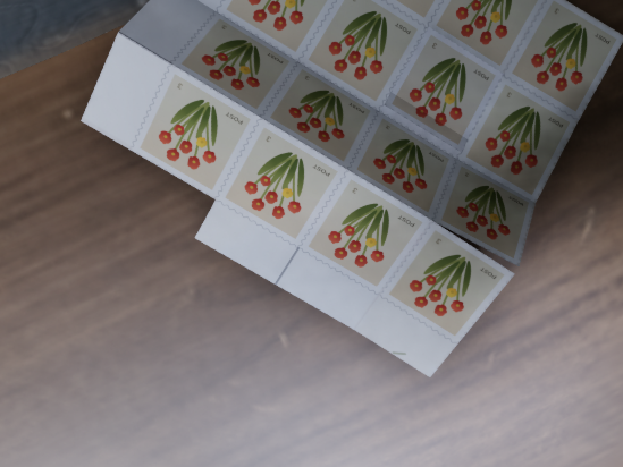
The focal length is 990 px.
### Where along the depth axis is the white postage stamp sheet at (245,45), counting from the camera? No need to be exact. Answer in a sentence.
I'd say 0.23 m.

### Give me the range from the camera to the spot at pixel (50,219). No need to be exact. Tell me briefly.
0.24 m or so.

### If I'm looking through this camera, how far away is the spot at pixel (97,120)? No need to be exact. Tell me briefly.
Looks like 0.23 m.

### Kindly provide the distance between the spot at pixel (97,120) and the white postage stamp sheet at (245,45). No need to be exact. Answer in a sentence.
They're about 0.04 m apart.

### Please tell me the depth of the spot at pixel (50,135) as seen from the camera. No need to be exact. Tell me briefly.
Roughly 0.24 m.

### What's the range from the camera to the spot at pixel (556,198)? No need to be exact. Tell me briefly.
Close to 0.25 m.

